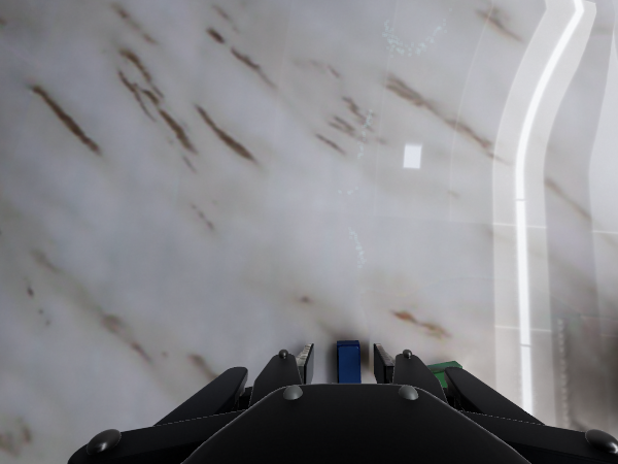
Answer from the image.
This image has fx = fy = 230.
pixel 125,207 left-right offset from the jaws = left: 169 mm
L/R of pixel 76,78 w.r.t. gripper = left
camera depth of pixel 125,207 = 183 mm
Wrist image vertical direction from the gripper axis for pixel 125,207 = up
